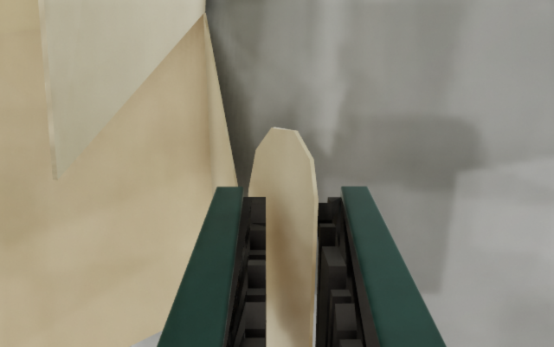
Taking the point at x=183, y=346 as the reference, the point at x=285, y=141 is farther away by 0.9 inches.
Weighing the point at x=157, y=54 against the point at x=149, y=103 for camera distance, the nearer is the point at x=157, y=54.
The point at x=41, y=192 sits 4.4 inches from the camera.
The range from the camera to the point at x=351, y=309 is 2.2 inches.
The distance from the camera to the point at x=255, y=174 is 3.7 inches.
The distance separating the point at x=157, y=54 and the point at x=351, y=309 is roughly 2.1 inches.
